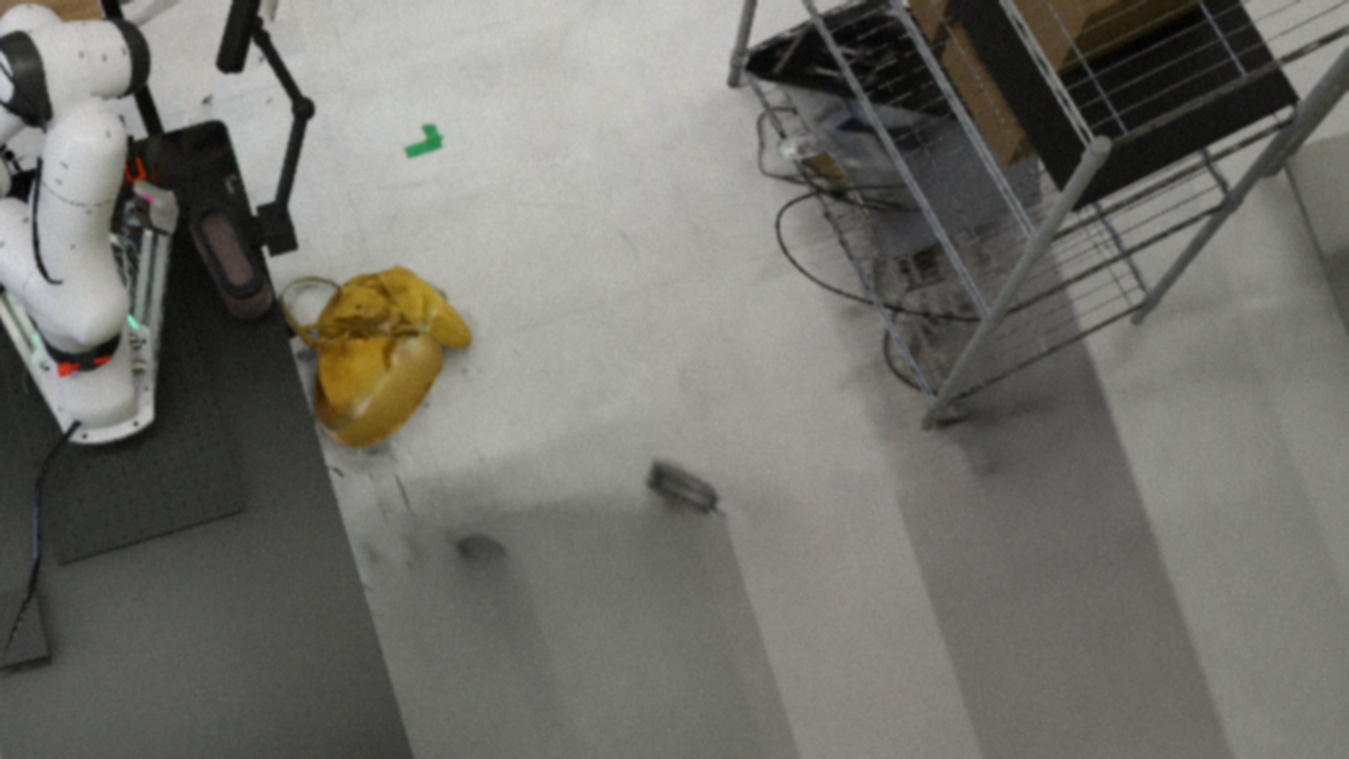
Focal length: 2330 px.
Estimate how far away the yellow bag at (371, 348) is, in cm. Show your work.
True size ≈ 28.6 cm
Edges: (316, 367), (462, 319)
Size in pixels = √((462 − 316)² + (367 − 319)²) = 154 px
Distance = focal length × true size ÷ size in pixels = 2330 × 28.6 ÷ 154 = 432.7 cm
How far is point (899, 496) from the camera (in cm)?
437.3
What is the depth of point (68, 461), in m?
3.617
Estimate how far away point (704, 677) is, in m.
4.296
